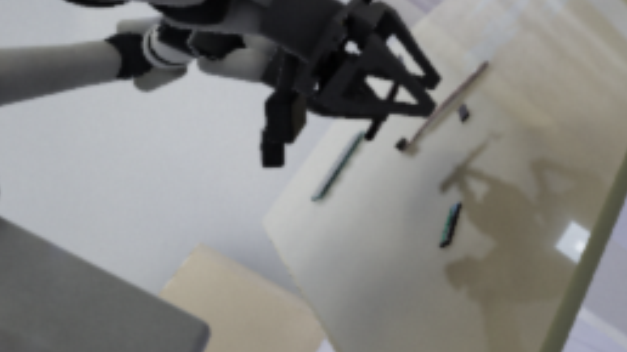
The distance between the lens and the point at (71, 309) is 616 millimeters.
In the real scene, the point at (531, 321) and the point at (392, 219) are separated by 292 millimeters, point to point.
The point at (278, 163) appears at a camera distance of 553 millimeters.
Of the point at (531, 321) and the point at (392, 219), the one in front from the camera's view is the point at (531, 321).
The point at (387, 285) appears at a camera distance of 419 millimeters.
